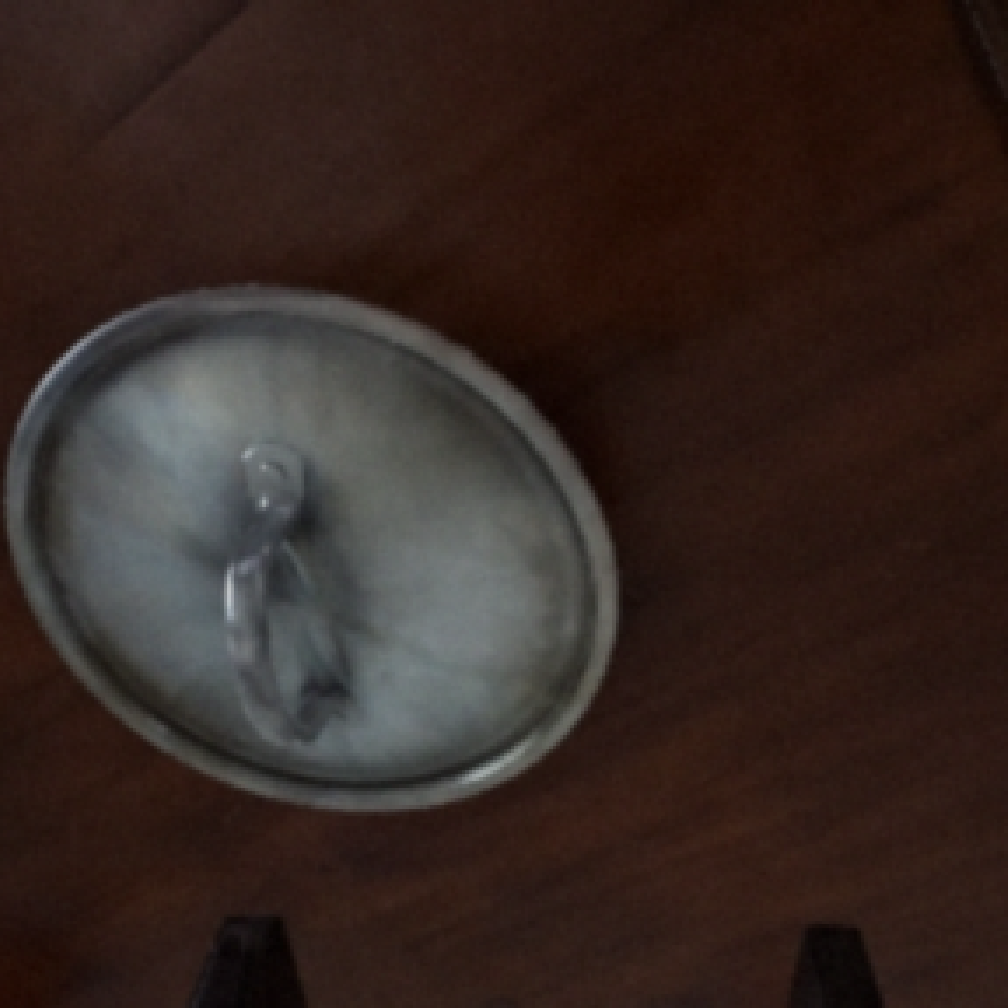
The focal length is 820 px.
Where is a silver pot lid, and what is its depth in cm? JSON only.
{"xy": [348, 600], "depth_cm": 25.2}
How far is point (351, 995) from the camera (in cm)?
41.0
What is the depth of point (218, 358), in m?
0.23
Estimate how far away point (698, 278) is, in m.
0.24
